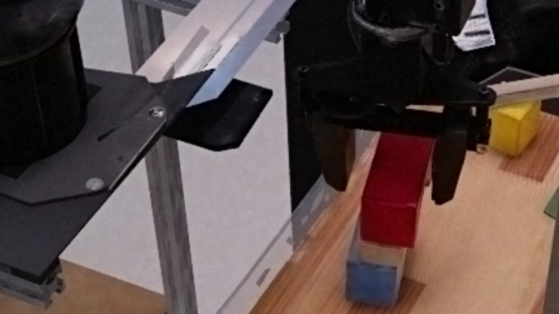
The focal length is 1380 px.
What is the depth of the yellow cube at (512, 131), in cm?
82.3
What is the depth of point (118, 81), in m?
0.797
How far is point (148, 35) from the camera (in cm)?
100.5
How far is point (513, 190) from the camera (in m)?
0.822
